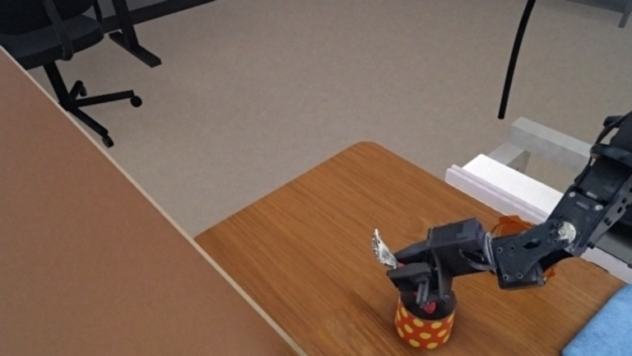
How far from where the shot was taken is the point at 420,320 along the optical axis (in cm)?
48.0

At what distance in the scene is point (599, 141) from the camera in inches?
16.17

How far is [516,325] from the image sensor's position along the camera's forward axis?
1.737ft

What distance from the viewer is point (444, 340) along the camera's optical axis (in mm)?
510

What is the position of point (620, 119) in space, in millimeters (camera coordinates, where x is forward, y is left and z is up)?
(408, -276, 53)

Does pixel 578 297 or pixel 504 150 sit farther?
pixel 504 150

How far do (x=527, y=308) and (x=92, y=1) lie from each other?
200.1 cm

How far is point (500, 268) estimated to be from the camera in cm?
39.8

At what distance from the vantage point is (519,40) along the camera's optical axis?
2.579ft

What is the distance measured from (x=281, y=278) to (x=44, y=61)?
1731mm

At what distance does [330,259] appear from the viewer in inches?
24.29

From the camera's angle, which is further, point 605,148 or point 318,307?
point 318,307

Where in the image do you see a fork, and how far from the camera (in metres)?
[385, 255], 0.474 metres

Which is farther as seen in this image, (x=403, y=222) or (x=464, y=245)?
(x=403, y=222)

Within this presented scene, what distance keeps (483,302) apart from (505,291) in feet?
0.118

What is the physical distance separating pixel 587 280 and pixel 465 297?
0.162 metres

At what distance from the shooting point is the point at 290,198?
28.17 inches

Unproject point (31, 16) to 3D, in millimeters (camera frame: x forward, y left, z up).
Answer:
(1725, 1089, 616)
